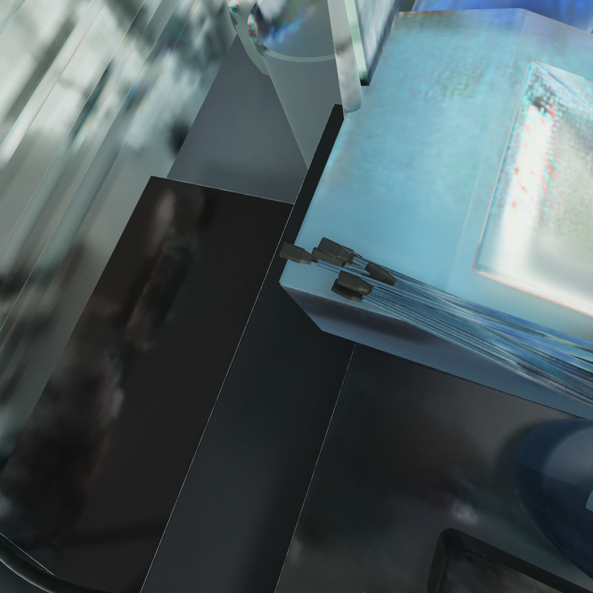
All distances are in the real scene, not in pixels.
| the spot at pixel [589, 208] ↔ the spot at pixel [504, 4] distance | 173 mm. |
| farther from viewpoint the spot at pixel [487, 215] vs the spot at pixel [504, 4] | The spot at pixel [504, 4]. |
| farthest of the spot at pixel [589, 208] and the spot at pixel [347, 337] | The spot at pixel [347, 337]. |
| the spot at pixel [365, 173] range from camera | 220 mm. |
